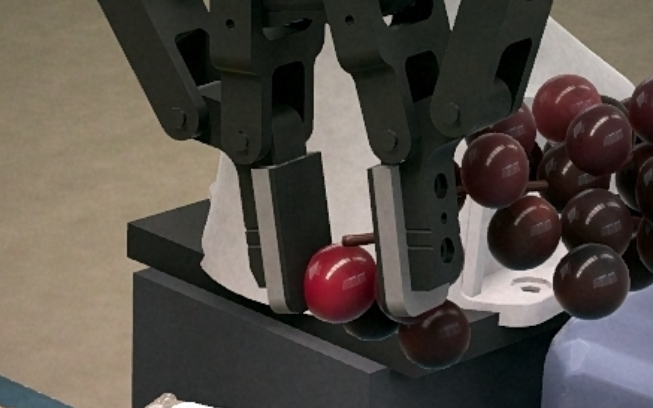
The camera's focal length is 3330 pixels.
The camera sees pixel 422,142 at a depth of 80 centimetres.
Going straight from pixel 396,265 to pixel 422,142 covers 3 centimetres.
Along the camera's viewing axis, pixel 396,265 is 80 centimetres out.
